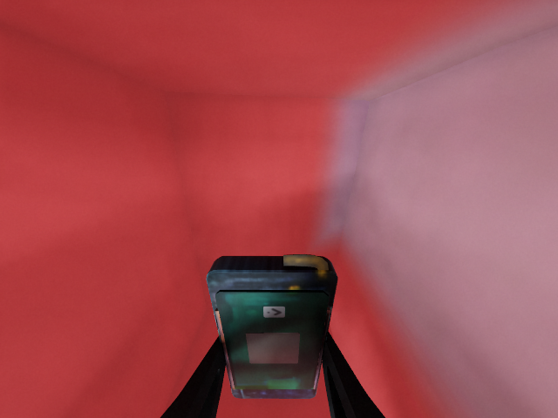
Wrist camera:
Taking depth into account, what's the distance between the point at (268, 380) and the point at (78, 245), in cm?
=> Approx. 11.9 cm.
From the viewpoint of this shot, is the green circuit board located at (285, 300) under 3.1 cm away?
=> No.
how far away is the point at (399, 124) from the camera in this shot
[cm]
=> Approx. 8.4 cm.
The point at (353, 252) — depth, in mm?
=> Approx. 128 mm.
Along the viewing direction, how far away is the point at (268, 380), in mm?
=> Approx. 100 mm.
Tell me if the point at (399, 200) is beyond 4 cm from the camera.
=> Yes.
